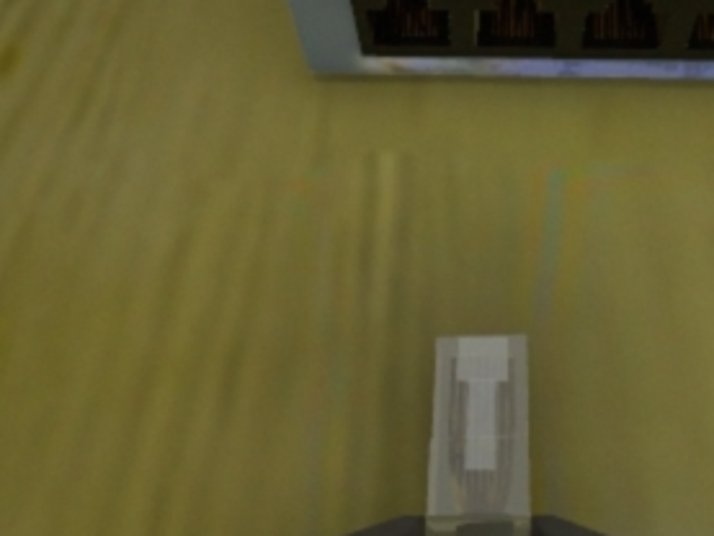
<question>What is the distance between the camera and the spot at column 534, row 39? (in centimetres) Round it.</question>
<answer>11 centimeters</answer>
<question>Find the real distance, not the image one, between the spot at column 704, row 27 and the spot at column 341, row 3. (in centimetres) Round it.</question>
<answer>6 centimeters</answer>
<question>Tell me how far it is between the spot at column 501, row 3 and the spot at column 534, row 39. (in centimetres) Round it.</question>
<answer>1 centimeter</answer>
<question>What's the distance to the spot at column 313, row 60 from the camera position? (in centimetres) Round it.</question>
<answer>11 centimeters</answer>
